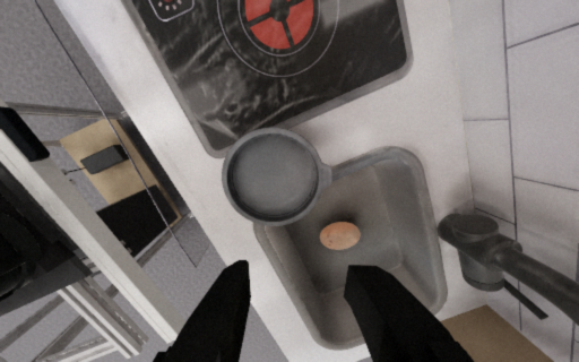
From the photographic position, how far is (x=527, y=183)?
0.146 metres

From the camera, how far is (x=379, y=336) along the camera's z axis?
6.4cm

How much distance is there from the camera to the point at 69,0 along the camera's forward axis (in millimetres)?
133

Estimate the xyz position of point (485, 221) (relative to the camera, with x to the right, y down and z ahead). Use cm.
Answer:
(18.5, 3.8, 17.4)

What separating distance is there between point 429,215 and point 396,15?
18.6cm

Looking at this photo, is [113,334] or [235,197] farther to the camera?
[113,334]

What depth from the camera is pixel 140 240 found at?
572 millimetres

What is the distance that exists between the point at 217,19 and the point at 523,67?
0.214 metres

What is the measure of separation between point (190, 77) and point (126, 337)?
33.2cm

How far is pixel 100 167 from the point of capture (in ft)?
2.172

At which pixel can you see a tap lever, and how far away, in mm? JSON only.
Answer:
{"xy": [524, 301], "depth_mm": 170}

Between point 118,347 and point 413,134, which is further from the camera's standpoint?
point 118,347

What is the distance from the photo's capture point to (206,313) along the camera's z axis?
0.061 metres

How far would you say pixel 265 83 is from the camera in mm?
152

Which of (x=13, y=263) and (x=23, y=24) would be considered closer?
(x=13, y=263)

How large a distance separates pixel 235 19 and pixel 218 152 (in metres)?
0.102

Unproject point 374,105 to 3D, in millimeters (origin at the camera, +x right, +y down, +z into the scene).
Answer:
(77, -68, 167)

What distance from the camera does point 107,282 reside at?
94.0 centimetres
